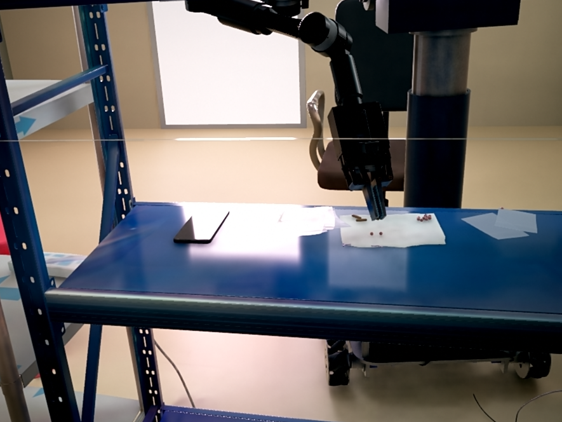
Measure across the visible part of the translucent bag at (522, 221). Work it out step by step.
Physical size ≈ 6.8 cm
Edges: (497, 216), (536, 224)
Size in the image = sqrt((536 - 497)^2 + (224 - 216)^2) = 40 px
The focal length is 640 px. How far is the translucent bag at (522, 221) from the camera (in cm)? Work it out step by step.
Depth = focal length * physical size / size in the image = 640 * 6.8 / 40 = 108.8 cm
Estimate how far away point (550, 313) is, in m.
0.896
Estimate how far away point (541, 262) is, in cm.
102.9
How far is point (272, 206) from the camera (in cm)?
132.6
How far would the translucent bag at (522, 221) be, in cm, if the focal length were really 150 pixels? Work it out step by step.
Depth = focal length * physical size / size in the image = 150 * 6.8 / 40 = 25.5 cm
